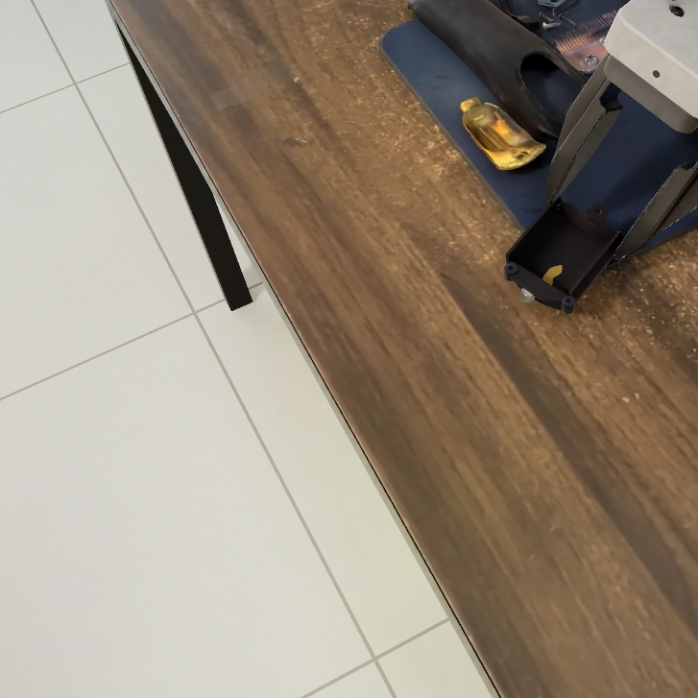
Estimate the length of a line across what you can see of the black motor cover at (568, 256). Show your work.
Real size ≈ 3.8 cm
Endpoints: (528, 227), (597, 278)
Size in the image = √((597 − 528)² + (278 − 227)²) = 86 px
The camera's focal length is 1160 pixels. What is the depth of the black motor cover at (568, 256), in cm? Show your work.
Distance from the camera = focal length × real size ÷ size in the image = 1160 × 3.8 ÷ 86 = 51.3 cm
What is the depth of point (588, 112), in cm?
49.7
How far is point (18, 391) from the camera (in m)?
1.511
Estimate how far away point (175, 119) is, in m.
0.647
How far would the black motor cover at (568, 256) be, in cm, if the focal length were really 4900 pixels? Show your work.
Distance from the camera = focal length × real size ÷ size in the image = 4900 × 3.8 ÷ 86 = 216.5 cm
